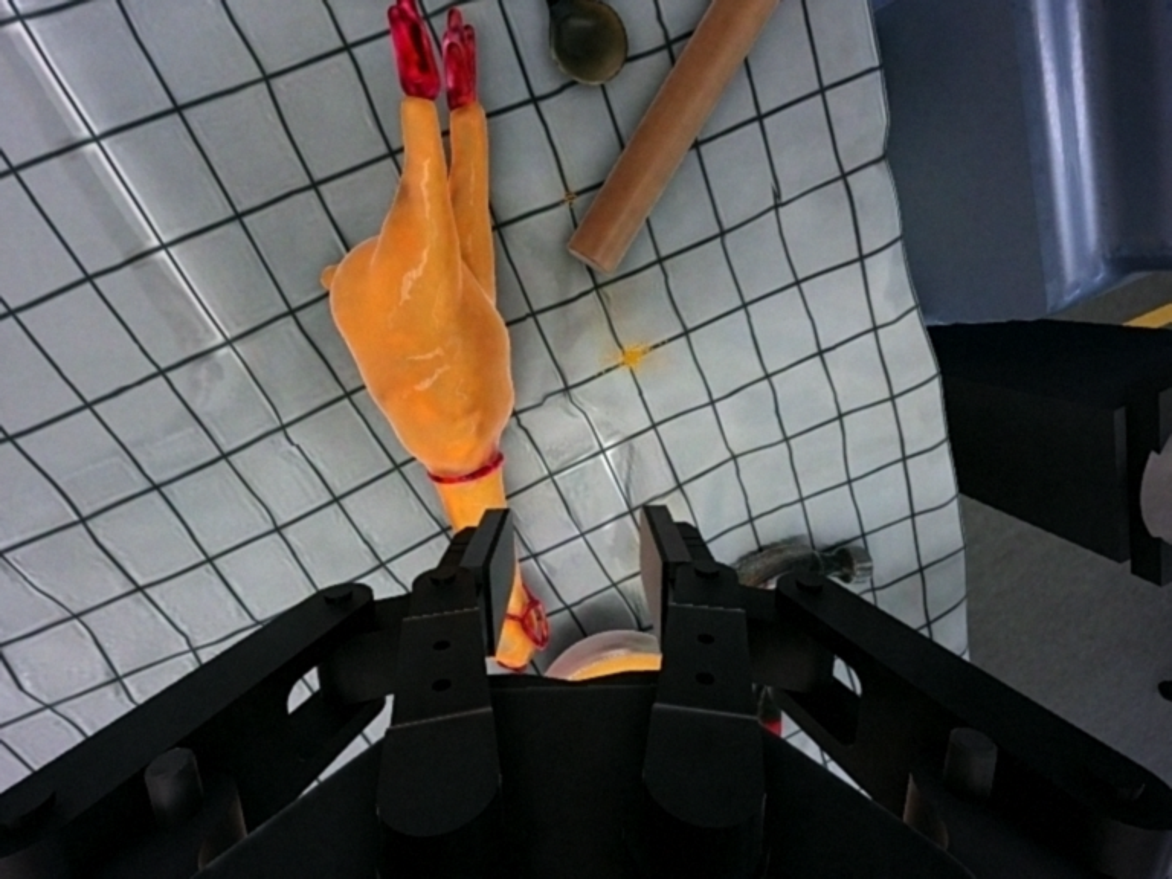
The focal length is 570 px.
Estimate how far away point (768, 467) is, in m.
0.362
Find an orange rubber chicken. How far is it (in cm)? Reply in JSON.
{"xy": [438, 313], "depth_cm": 23.0}
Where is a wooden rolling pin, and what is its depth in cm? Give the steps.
Location: (652, 168)
Edge pixels: (647, 110), (694, 139)
Size in pixels = sqrt((694 - 647)**2 + (139 - 110)**2) = 55 px
Real size ~ 2.7 cm
Depth = focal length * real size / size in pixels = 570 * 2.7 / 55 = 28.0 cm
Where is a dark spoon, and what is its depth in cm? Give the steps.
Location: (594, 28)
Edge pixels: (549, 41), (627, 41)
Size in pixels = 627 - 549 = 78 px
Real size ~ 3.6 cm
Depth = focal length * real size / size in pixels = 570 * 3.6 / 78 = 26.3 cm
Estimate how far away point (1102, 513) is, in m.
0.458
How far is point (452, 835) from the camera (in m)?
0.051
